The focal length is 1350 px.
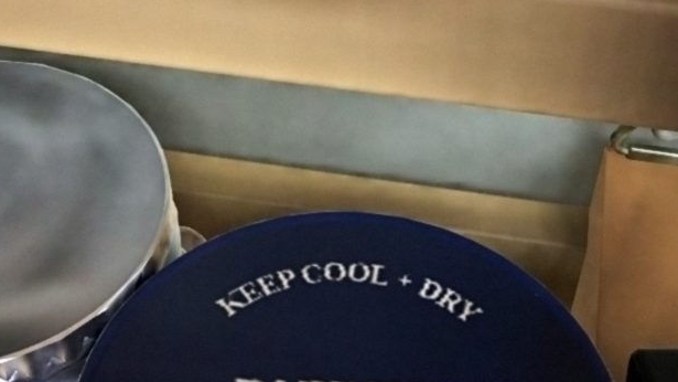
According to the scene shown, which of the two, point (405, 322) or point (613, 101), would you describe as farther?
point (405, 322)

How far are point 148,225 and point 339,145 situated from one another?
0.055 metres

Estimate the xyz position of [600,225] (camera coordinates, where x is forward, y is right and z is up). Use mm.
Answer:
(161, 31, -4)

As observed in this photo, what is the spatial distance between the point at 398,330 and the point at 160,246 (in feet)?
0.084

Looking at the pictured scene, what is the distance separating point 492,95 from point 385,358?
45 millimetres

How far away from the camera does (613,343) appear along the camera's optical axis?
149 mm

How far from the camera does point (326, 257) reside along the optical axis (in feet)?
0.433

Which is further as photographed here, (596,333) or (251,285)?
(596,333)

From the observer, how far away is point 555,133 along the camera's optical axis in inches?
6.89

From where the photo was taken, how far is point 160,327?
0.126 metres

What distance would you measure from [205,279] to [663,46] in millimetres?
61

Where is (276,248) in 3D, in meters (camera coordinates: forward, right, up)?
(0.132, -0.006, -0.006)

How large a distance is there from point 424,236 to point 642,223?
1.48 inches

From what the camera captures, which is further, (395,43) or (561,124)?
(561,124)

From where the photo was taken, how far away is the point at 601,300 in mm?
152

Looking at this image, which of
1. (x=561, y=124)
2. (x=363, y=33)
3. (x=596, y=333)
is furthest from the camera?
(x=561, y=124)

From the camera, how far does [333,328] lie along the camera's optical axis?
0.415 feet

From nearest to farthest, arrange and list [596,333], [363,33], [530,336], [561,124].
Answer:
[363,33] < [530,336] < [596,333] < [561,124]

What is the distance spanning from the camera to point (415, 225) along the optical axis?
5.31 inches

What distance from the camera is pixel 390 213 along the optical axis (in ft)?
0.577

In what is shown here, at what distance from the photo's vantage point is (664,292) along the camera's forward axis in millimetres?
153

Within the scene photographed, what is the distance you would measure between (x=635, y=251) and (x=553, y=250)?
18mm

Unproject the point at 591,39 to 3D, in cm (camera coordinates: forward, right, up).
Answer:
(8.1, 1.5, 0.9)
